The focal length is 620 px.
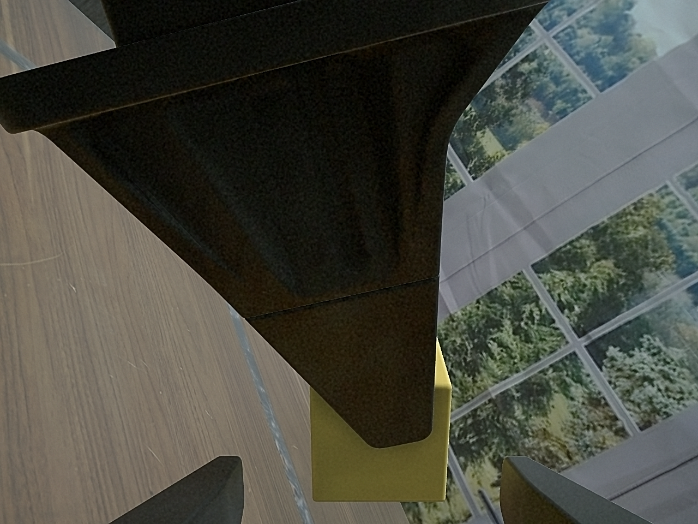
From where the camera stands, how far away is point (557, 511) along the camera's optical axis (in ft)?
0.277

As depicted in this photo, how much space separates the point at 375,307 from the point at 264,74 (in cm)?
3.5

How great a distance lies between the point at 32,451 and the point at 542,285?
62.5cm

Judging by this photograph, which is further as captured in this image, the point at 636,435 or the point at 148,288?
the point at 636,435

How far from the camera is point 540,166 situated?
84.1cm

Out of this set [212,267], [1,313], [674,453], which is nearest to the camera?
[212,267]

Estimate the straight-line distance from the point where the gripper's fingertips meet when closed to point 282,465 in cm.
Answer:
47.4

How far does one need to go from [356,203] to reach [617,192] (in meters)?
0.782

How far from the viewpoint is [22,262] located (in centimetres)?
40.1

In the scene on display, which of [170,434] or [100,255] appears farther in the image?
[100,255]

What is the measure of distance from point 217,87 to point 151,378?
416 millimetres

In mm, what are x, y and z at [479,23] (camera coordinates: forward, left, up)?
(64, -13, 24)

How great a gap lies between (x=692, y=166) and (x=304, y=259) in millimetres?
803

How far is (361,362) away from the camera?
9.5 centimetres

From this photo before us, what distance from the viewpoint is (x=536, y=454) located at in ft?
2.372

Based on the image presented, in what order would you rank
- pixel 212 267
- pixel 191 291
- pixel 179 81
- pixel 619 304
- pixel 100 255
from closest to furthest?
pixel 179 81 → pixel 212 267 → pixel 100 255 → pixel 191 291 → pixel 619 304

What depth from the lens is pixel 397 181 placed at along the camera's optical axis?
0.256 ft

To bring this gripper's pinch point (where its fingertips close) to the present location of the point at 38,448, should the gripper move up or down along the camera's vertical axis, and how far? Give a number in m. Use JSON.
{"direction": "down", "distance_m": 0.061}

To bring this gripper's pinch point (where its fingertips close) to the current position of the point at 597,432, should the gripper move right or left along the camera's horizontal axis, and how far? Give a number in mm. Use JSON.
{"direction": "right", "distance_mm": 276}

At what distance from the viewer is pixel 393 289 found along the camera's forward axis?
87 millimetres

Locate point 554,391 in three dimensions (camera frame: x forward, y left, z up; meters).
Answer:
(0.740, -0.243, -0.153)

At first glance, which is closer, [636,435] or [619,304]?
[636,435]

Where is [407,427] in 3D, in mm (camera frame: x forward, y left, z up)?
(104, -10, -28)

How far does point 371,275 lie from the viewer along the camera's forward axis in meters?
0.086

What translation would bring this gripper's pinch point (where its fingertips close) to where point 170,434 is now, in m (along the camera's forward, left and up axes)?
(0.327, 0.129, -0.083)

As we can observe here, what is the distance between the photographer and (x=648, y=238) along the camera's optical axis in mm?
752

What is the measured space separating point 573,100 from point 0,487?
79.6cm
